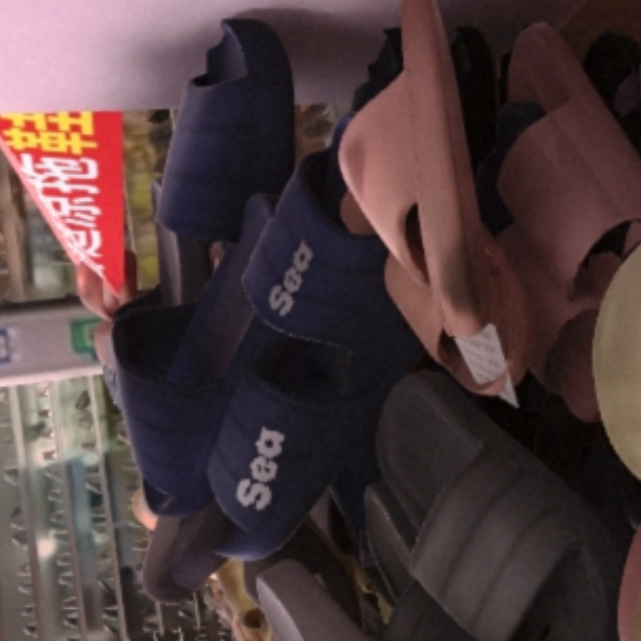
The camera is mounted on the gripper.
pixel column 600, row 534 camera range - 41.6 centimetres
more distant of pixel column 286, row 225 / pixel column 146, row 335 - pixel column 146, row 335
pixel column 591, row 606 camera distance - 41.5 centimetres
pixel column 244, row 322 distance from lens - 60.1 centimetres
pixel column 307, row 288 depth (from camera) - 52.6 centimetres
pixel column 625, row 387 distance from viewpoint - 21.0 centimetres
